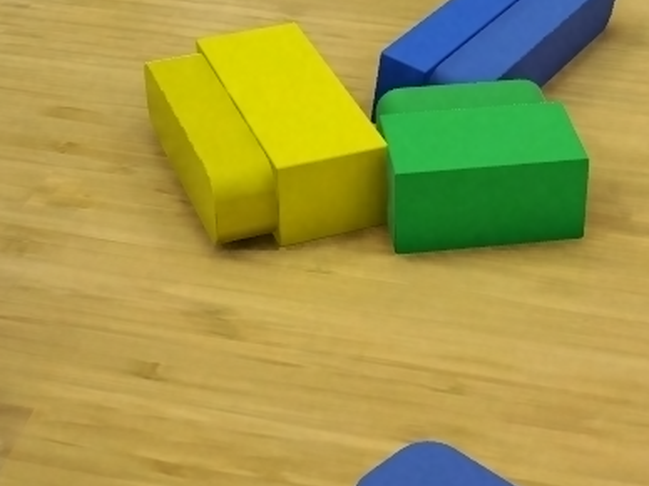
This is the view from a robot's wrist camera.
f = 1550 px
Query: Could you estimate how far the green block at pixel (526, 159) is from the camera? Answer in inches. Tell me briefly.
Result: Depth: 19.4 inches.
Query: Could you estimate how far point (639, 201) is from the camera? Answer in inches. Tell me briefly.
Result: Depth: 20.8 inches.
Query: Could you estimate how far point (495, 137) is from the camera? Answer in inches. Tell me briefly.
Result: Depth: 19.9 inches.
